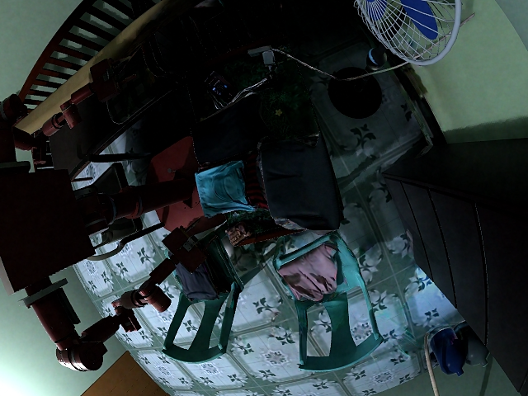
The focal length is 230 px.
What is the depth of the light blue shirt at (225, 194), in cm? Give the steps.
Actual size ≈ 18.5 cm
Opposite edges: (217, 166), (231, 211)
Size in pixels = sqrt((231 - 217)^2 + (211 - 166)^2) = 47 px
Depth = focal length * actual size / size in pixels = 230 * 18.5 / 47 = 90.5 cm
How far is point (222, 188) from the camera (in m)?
0.888
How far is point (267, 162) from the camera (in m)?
0.753
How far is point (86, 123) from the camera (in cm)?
118.0
